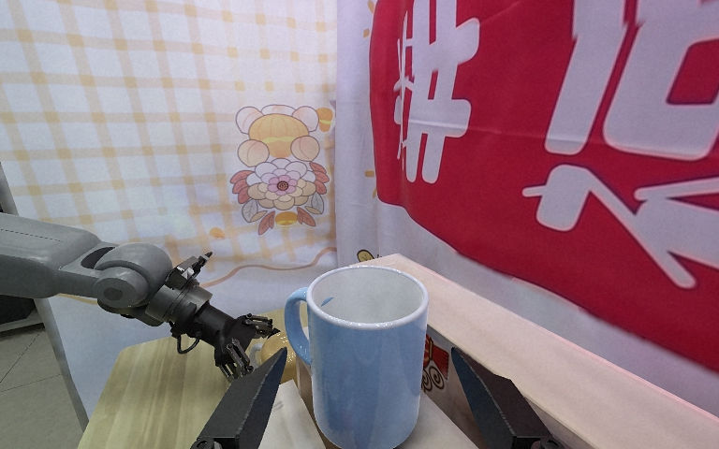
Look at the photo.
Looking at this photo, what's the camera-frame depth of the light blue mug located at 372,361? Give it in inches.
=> about 6.0 inches
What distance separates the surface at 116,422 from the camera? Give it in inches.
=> about 17.2 inches
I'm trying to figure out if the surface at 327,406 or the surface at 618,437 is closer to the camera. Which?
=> the surface at 618,437
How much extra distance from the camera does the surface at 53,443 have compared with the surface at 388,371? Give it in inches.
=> about 38.4 inches
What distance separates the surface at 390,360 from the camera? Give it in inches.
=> about 6.1 inches
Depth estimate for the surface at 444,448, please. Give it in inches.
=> about 7.1 inches
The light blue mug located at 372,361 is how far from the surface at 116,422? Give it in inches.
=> about 20.9 inches
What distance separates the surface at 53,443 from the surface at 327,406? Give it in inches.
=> about 68.1 inches
